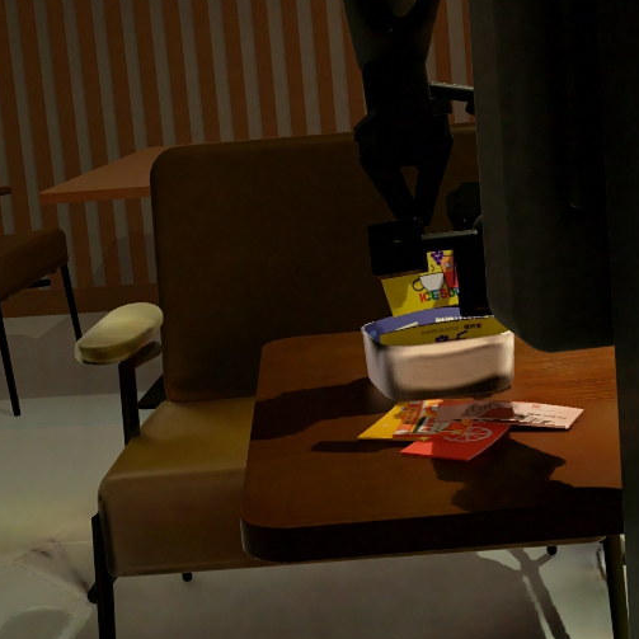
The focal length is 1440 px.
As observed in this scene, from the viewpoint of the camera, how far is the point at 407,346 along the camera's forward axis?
123.5 centimetres

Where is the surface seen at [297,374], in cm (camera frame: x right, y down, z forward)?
(-2.1, 5.3, 139.2)

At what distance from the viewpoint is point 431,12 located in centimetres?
122.2

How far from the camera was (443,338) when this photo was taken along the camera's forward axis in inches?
49.67

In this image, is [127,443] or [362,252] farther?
[362,252]

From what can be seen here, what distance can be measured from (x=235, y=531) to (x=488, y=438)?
686 mm

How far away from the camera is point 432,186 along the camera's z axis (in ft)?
3.999

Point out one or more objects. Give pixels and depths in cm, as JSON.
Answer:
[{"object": "orange printed paper", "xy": [422, 414], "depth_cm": 118.3}, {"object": "white dish", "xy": [463, 372], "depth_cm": 124.8}, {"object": "pale pink illustrated card", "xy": [491, 414], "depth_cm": 115.8}]

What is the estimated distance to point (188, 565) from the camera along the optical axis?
1755 millimetres

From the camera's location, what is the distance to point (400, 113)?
3.982 ft

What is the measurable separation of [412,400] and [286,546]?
309 mm

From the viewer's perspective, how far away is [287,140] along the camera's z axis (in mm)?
2217

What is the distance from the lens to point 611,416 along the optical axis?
1161 millimetres

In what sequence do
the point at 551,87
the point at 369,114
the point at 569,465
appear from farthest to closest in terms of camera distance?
the point at 369,114
the point at 569,465
the point at 551,87

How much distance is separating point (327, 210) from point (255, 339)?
22.6cm

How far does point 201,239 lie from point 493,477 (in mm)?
1240

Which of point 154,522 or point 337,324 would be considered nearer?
point 154,522

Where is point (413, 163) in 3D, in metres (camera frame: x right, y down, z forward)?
(0.083, -0.137, 1.261)
